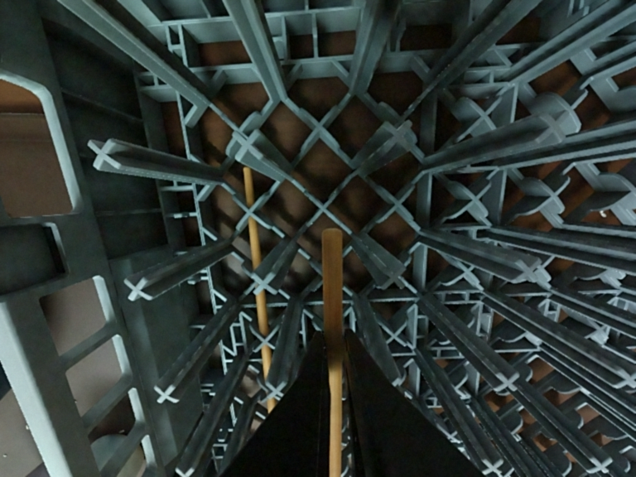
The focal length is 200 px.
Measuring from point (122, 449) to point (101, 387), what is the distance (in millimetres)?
129

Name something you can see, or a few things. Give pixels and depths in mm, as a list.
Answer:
- wooden chopstick (256, 239): 150 mm
- grey dishwasher rack (111, 233): 127 mm

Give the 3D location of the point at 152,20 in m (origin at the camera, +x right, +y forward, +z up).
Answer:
(-0.104, 0.126, 0.138)

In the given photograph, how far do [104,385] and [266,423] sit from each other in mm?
292

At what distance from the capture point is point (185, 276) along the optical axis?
104 mm

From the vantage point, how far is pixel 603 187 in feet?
0.481

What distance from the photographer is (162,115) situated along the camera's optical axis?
0.157 meters

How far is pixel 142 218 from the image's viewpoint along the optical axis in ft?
0.493

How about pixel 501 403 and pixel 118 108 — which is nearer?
pixel 118 108

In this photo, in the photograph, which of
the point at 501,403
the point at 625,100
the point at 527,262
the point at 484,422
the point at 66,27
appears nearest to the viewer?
the point at 527,262

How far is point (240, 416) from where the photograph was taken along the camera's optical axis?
177 millimetres

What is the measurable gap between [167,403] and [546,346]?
12.32 inches

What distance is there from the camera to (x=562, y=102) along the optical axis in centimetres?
12.5

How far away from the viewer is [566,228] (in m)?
0.151

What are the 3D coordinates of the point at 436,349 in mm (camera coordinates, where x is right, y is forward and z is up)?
(105, 177, -99)

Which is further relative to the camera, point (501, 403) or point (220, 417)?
point (501, 403)

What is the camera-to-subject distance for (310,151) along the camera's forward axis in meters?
0.160

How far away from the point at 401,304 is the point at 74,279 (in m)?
0.223
